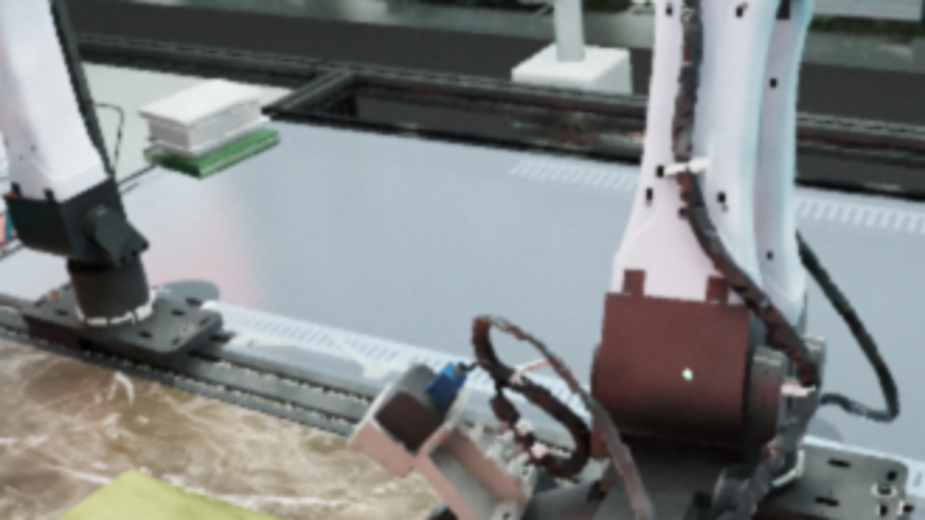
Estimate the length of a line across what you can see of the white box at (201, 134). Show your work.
Actual size ≈ 14.0 cm
Edge pixels: (152, 144), (266, 122)
Size in pixels = √((266 − 152)² + (144 − 122)²) = 116 px
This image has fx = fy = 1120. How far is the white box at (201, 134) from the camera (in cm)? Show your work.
Distance = focal length × actual size / size in pixels = 1120 × 14.0 / 116 = 135.2 cm
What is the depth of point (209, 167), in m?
1.355
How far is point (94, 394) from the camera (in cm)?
95.5
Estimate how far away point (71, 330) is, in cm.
101.3
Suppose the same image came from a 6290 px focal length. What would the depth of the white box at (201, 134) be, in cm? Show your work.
Distance = focal length × actual size / size in pixels = 6290 × 14.0 / 116 = 759.1 cm
